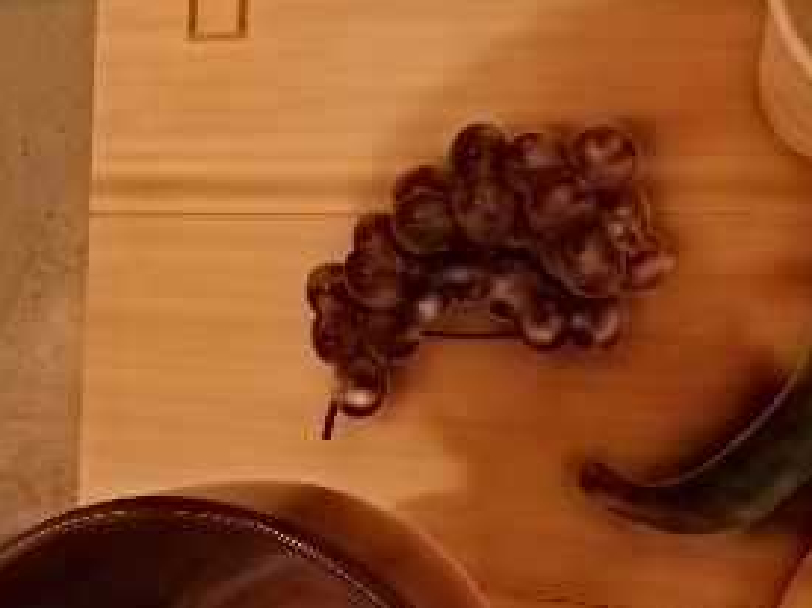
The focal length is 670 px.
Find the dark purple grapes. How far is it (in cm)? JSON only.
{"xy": [544, 178], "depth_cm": 22.4}
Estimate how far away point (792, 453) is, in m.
0.217
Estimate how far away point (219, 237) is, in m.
0.289
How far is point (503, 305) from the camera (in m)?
0.241
